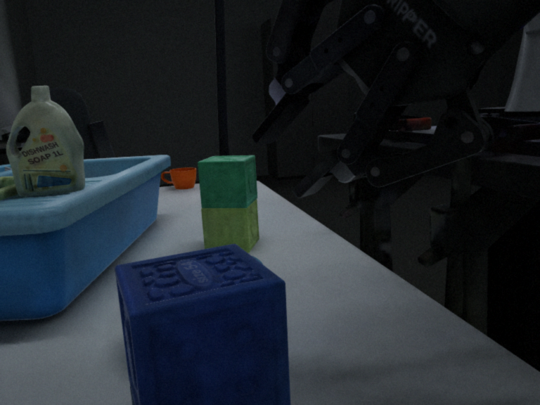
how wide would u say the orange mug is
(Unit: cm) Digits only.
7.7

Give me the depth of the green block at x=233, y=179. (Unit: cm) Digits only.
51.5

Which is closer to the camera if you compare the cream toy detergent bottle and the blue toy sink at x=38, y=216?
blue toy sink

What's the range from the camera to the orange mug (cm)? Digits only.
94.5

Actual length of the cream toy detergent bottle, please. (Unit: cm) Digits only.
9.3

